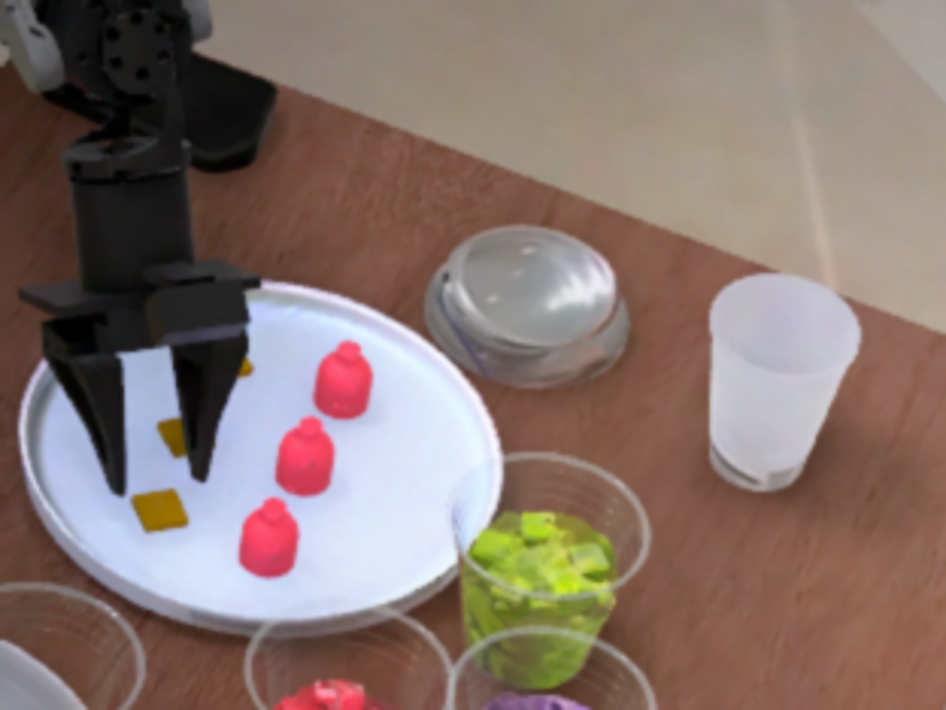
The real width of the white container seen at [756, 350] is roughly 0.07 meters.
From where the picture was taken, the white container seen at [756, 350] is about 3.51 meters away.
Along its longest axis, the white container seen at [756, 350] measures 0.11 meters.
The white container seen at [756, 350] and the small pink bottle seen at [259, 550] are 0.29 meters apart.
